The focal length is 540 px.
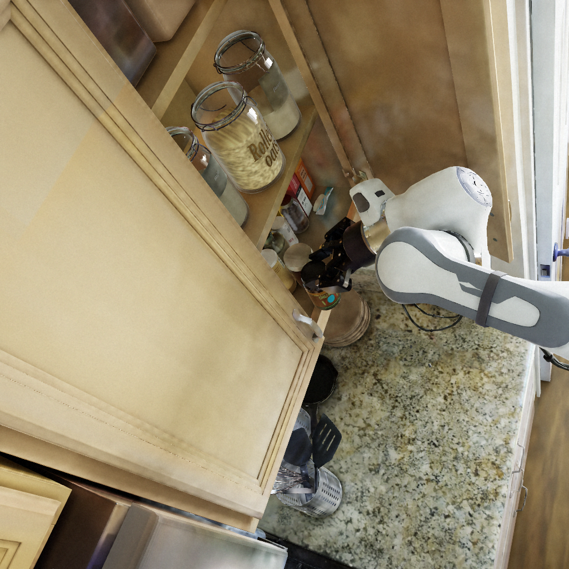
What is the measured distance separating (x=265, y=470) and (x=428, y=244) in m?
0.50

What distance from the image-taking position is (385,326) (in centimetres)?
159.7

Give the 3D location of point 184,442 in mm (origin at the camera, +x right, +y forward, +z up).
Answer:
(-135, 737, -214)

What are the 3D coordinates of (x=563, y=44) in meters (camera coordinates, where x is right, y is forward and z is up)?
(0.573, 1.116, 0.493)

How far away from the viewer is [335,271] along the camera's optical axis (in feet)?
3.06

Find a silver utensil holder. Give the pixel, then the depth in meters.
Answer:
(329, 508), 1.352 meters

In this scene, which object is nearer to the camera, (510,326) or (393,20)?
(510,326)

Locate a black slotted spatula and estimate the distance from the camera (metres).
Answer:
(322, 451), 1.256 metres

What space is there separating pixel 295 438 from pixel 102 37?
915mm

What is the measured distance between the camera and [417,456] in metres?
1.38

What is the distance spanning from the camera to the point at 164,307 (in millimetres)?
668

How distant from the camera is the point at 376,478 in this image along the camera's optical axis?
1.39m

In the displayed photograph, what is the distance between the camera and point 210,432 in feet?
2.58

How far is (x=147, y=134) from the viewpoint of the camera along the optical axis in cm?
59.1

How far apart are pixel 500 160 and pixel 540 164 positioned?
462 mm

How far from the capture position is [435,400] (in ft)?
4.71

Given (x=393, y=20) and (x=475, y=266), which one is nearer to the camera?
(x=475, y=266)

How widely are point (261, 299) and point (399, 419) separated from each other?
2.499ft
